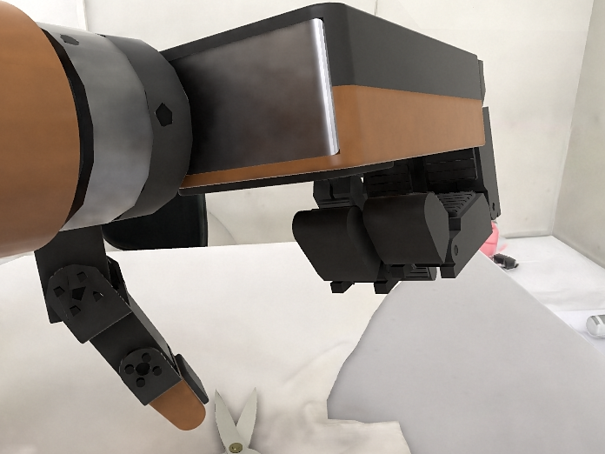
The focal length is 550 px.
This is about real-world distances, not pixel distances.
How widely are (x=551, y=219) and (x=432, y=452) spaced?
1.558m

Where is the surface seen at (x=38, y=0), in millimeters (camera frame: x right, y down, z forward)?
(-633, -544, 1348)

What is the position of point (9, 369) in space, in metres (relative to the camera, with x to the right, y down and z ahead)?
(-0.278, 0.135, 0.529)

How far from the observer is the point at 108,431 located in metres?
0.448

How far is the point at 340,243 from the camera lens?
0.196 metres

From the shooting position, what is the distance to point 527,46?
158.9 cm

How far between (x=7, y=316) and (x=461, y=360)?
49.7cm

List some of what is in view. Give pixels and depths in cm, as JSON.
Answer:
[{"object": "small striped bottle", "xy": [604, 328], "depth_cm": 118.0}]

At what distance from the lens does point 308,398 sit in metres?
0.488

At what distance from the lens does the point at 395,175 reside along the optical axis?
9.63 inches

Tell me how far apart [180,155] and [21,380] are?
47.3 centimetres

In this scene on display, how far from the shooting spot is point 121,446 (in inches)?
17.03

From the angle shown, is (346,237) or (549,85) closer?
(346,237)

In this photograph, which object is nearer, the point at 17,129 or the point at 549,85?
the point at 17,129

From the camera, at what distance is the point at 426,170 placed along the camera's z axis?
0.788 ft

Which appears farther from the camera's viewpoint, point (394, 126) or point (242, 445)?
point (242, 445)

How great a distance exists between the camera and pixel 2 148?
9.0 cm
